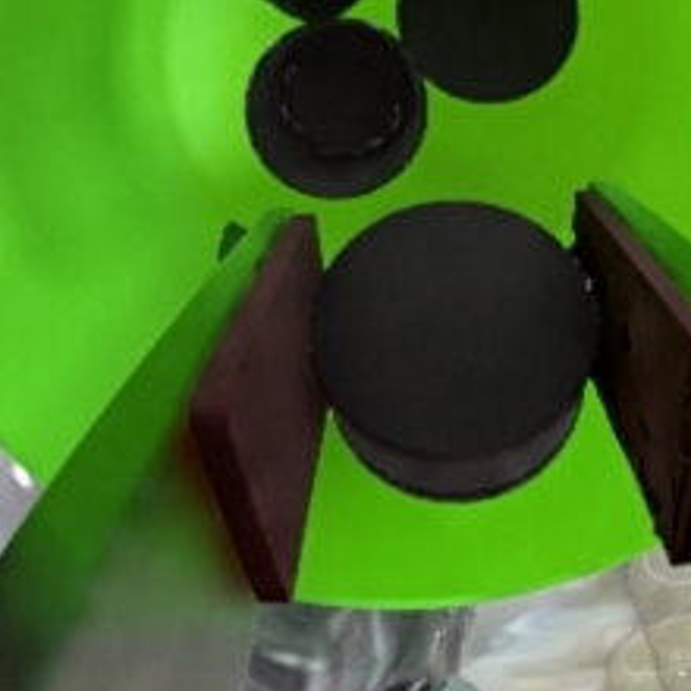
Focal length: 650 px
[request] Is the black cap at [504, 39] located more distant from the camera compared to the spot at [510, 485]? Answer yes or no.
[reply] yes
[request] Give me the range from the camera to the spot at [312, 312]. Report lengths in inches.
[reply] roughly 2.8 inches
[request] Can you tell how far the spot at [20, 108] is from the camera in inches?
[reply] roughly 3.3 inches
